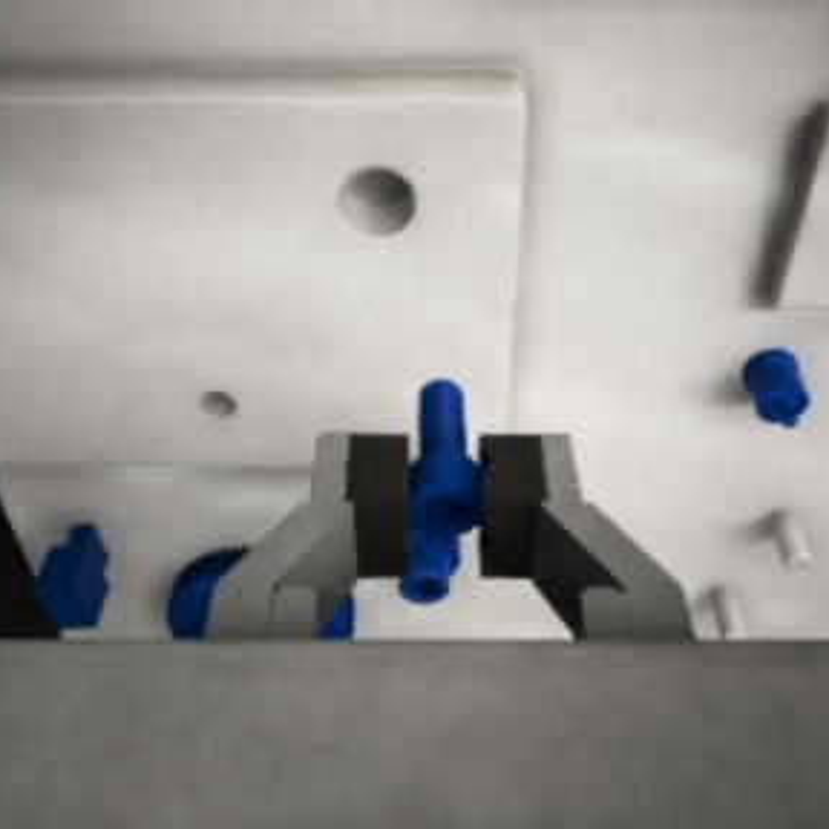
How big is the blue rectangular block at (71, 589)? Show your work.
Real size ≈ 3.1 cm
Endpoints: (71, 529), (71, 630)
Apparent size = 630 − 529 = 101 px
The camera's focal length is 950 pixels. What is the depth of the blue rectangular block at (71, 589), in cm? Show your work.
Depth = focal length × real size ÷ apparent size = 950 × 3.1 ÷ 101 = 29.2 cm
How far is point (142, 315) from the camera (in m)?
0.226
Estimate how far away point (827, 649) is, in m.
0.109
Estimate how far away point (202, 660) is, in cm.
10.8
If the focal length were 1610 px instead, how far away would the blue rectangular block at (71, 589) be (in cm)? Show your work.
Depth = focal length × real size ÷ apparent size = 1610 × 3.1 ÷ 101 = 49.4 cm
